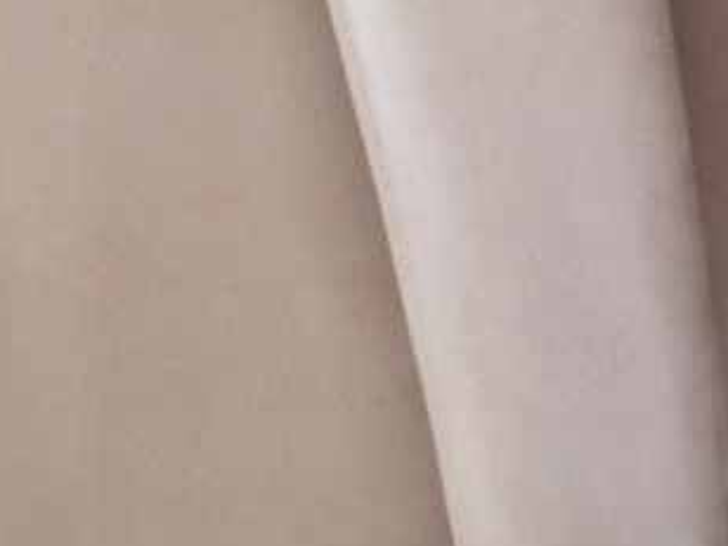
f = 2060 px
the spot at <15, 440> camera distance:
9.9cm
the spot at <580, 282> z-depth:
8.2cm
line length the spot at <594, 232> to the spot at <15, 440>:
3.2cm
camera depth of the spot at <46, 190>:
9.6cm
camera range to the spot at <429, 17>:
8.0cm
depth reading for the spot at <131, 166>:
9.7cm
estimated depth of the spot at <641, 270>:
8.3cm
